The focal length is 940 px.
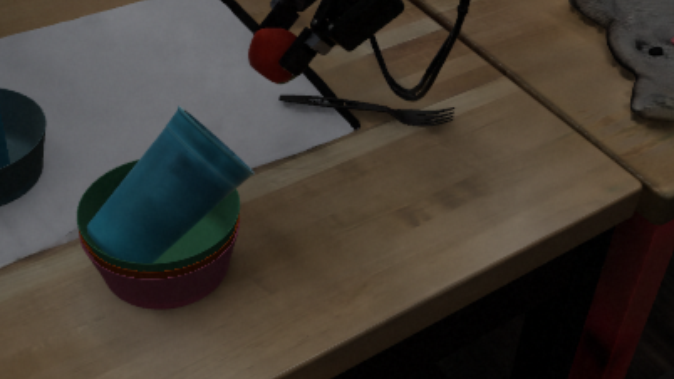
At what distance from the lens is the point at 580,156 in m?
0.896

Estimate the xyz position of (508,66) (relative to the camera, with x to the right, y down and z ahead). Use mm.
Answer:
(185, -133, 1006)

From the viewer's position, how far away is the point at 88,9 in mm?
1059

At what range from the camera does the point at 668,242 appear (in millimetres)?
940

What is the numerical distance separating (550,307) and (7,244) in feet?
1.719

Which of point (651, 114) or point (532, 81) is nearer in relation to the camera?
point (651, 114)

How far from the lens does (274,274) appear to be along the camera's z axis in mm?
775

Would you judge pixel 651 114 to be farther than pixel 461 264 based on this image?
Yes

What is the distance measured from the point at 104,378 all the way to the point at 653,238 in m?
0.537

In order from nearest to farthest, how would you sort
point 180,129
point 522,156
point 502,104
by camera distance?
1. point 180,129
2. point 522,156
3. point 502,104

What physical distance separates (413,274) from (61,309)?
0.275m

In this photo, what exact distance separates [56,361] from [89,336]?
0.100ft

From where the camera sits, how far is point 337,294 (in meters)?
0.760

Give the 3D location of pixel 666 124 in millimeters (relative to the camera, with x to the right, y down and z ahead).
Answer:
(336, -67, 937)

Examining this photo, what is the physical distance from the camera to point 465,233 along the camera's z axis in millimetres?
814

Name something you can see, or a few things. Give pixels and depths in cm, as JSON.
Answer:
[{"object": "red round toy", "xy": [267, 59], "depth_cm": 77.3}, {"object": "light blue cup", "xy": [134, 230], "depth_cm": 70.6}]

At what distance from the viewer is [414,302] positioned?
2.474 feet

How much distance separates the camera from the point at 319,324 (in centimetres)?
73.6
